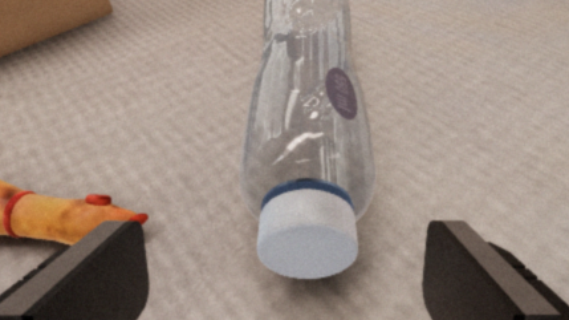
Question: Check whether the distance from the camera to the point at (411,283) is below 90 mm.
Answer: no

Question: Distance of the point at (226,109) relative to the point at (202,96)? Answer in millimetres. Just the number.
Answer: 23

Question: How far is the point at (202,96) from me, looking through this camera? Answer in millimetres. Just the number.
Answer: 263

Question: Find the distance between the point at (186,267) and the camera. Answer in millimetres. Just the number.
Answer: 172

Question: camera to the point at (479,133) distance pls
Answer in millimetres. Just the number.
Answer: 227

